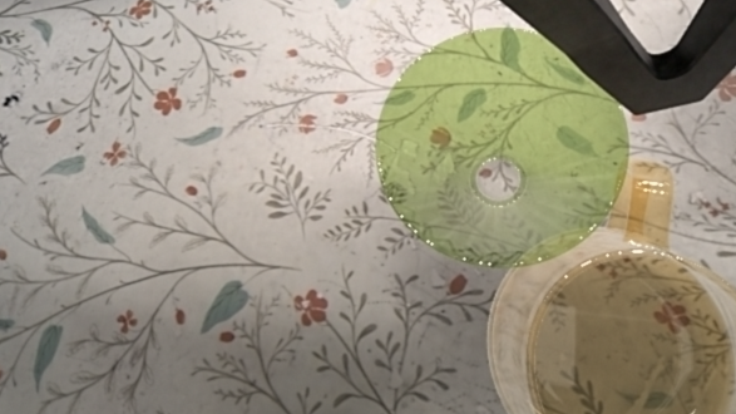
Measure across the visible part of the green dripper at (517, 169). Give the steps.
Actual span ≈ 9.6 cm
Opposite edges: (406, 69), (590, 235)
Apparent span = √((590 − 406)² + (235 − 69)²) = 248 px
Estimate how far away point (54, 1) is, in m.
0.351
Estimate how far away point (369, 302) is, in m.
0.253
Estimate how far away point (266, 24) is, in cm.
31.5
